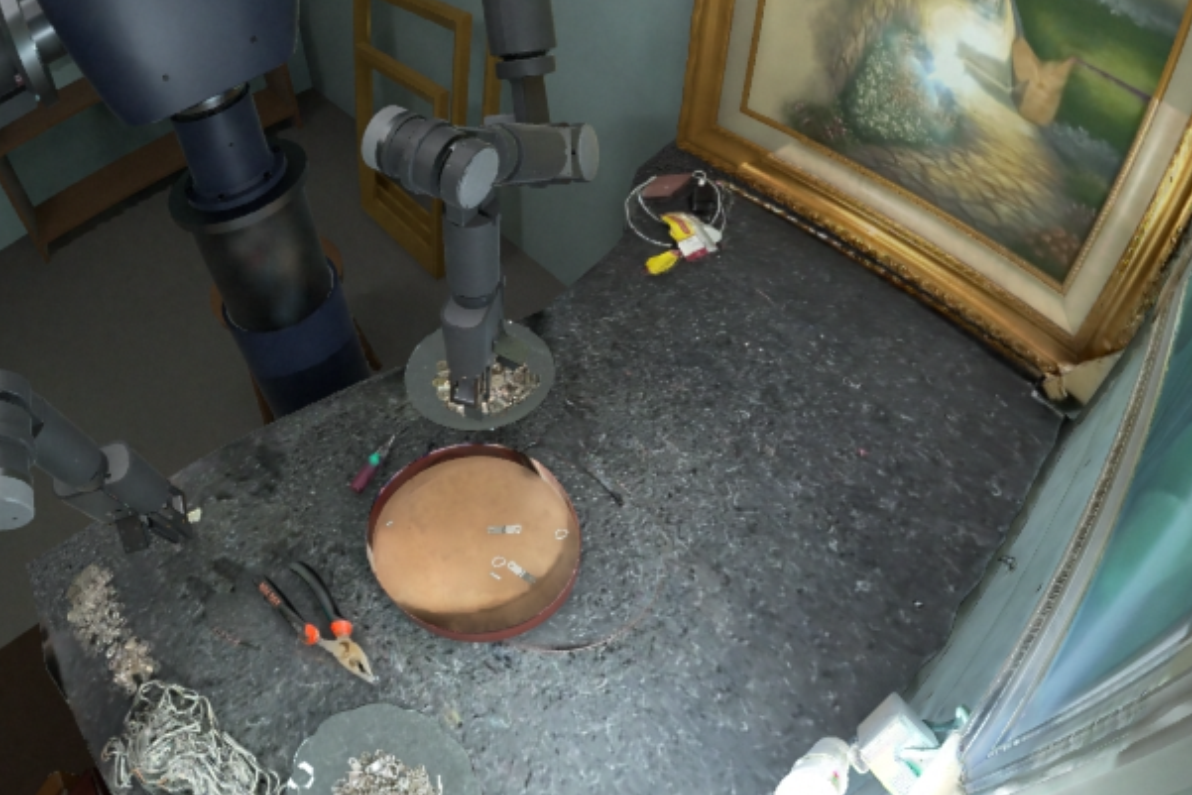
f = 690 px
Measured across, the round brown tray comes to 22 cm.
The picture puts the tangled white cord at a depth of 53 cm.
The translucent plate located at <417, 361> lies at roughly 86 cm from the camera.
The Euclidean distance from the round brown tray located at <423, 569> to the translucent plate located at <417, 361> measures 28 cm.
